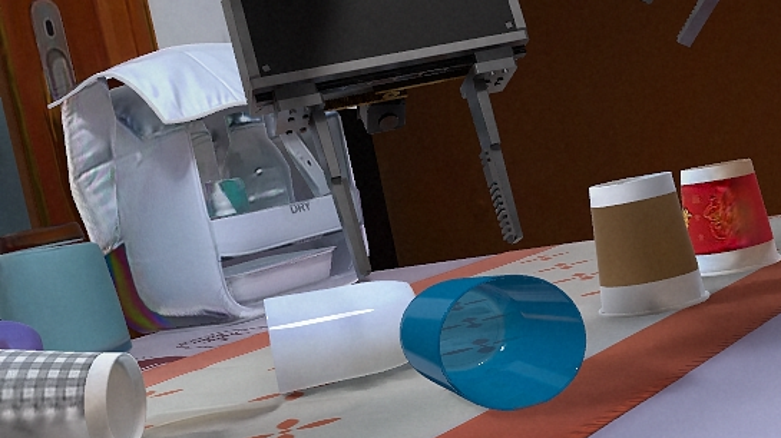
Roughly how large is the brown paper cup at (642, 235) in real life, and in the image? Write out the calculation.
Real size ≈ 8.7 cm
Endpoints: (633, 177), (656, 314)
Size in pixels = √((656 - 633)² + (314 - 177)²) = 139 px
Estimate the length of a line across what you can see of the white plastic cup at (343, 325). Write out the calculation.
Real size ≈ 5.6 cm
Endpoints: (337, 287), (352, 377)
Size in pixels = √((352 - 337)² + (377 - 287)²) = 91 px
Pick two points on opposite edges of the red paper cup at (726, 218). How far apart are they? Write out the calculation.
Real size ≈ 8.2 cm
Endpoints: (710, 164), (743, 271)
Size in pixels = √((743 - 710)² + (271 - 164)²) = 112 px
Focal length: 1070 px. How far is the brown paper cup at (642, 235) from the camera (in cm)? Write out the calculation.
Distance = focal length · real size / size in pixels = 1070 · 8.7 / 139 = 67.0 cm
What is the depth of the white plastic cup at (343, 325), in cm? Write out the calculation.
Distance = focal length · real size / size in pixels = 1070 · 5.6 / 91 = 65.8 cm
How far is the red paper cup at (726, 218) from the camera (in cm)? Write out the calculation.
Distance = focal length · real size / size in pixels = 1070 · 8.2 / 112 = 78.3 cm
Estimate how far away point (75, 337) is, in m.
1.03
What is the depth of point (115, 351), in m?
1.06
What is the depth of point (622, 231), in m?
0.68
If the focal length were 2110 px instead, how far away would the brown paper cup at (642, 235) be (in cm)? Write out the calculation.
Distance = focal length · real size / size in pixels = 2110 · 8.7 / 139 = 132.1 cm
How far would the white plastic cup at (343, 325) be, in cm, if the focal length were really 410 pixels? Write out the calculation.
Distance = focal length · real size / size in pixels = 410 · 5.6 / 91 = 25.2 cm
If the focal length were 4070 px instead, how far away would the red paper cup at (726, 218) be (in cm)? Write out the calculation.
Distance = focal length · real size / size in pixels = 4070 · 8.2 / 112 = 298.0 cm
